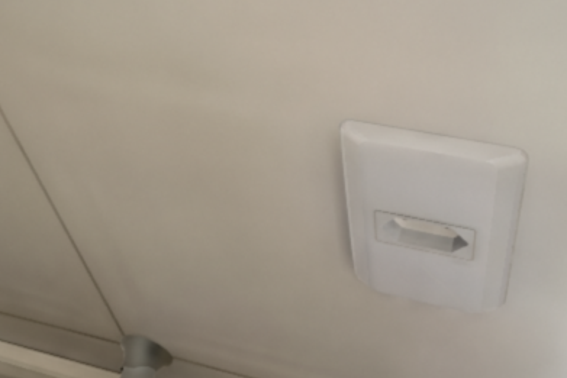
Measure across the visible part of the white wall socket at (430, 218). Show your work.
Actual size ~ 7.2 cm
Opposite edges: (346, 205), (517, 233)
Size in pixels = sqrt((517 - 346)**2 + (233 - 205)**2) = 173 px
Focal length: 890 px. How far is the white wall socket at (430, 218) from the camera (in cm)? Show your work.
Depth = focal length * actual size / size in pixels = 890 * 7.2 / 173 = 37.0 cm
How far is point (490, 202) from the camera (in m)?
0.342
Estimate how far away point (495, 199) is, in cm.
34.0
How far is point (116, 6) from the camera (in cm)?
33.7
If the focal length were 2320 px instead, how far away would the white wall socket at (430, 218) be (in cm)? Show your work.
Depth = focal length * actual size / size in pixels = 2320 * 7.2 / 173 = 96.6 cm
